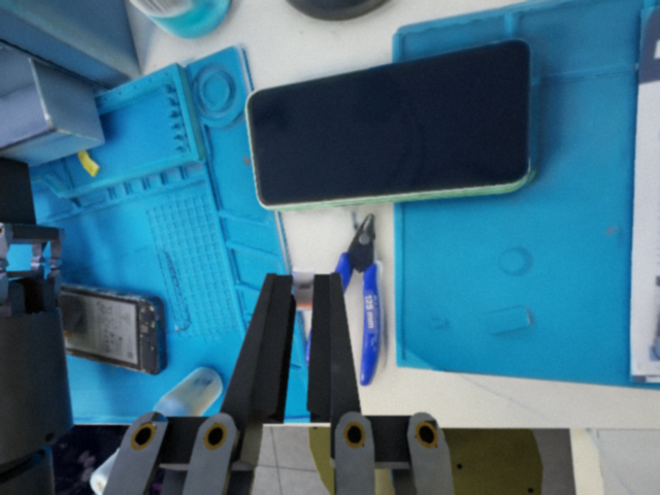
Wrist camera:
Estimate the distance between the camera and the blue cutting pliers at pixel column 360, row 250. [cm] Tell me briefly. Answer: Close to 17.7 cm.
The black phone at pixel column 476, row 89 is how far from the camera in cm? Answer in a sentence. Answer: I'd estimate 13.6 cm.
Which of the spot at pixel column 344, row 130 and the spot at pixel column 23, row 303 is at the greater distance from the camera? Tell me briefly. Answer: The spot at pixel column 23, row 303.
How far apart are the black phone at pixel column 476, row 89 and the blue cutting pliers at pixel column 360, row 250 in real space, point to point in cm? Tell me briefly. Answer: ~11.3 cm
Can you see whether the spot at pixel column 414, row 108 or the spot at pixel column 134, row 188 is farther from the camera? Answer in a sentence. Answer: The spot at pixel column 134, row 188 is more distant.
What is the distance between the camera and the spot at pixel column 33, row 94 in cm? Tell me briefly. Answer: About 20.7 cm from the camera.
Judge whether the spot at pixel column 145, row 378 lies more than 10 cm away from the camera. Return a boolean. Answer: true
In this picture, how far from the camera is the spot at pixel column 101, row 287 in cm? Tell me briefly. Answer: About 24.0 cm.
